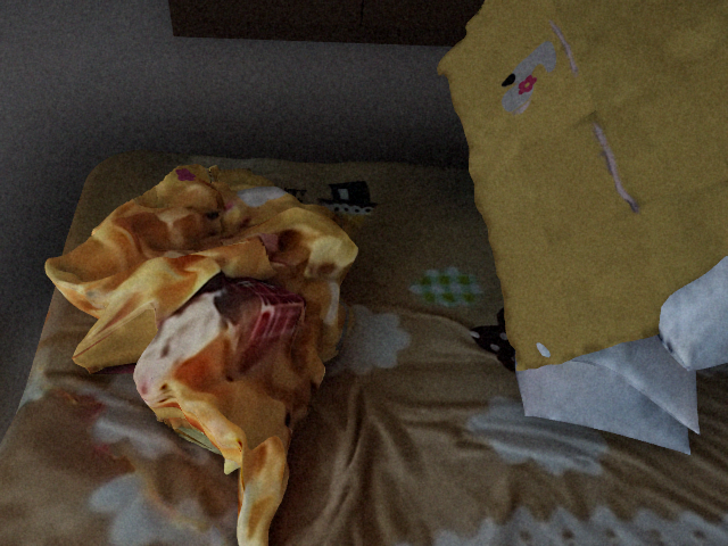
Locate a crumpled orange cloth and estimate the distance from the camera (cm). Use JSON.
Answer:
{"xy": [262, 463], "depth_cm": 91.5}

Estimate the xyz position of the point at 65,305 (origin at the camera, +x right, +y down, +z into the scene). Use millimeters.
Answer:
(-480, 52, 1132)

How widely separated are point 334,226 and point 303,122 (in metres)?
0.970

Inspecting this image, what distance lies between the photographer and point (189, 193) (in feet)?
4.028

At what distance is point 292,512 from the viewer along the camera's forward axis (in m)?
0.942

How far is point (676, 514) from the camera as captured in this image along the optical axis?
1010 millimetres

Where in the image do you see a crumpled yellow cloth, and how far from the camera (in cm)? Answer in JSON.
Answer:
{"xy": [311, 230], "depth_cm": 110.1}

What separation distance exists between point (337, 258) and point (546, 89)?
426 millimetres

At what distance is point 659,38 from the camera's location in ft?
3.377

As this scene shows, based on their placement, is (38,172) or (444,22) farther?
(444,22)

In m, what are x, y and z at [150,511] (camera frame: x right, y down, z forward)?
(-0.275, 0.307, 0.907)

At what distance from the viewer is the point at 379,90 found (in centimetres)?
213.8

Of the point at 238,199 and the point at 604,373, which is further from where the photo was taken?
the point at 238,199

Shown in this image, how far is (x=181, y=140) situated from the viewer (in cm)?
191.8

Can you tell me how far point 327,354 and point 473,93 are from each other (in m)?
0.533

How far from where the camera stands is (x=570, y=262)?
95.7 cm

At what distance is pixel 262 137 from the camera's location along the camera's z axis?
6.407ft

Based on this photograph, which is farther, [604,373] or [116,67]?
[116,67]

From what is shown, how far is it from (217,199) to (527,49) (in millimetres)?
590
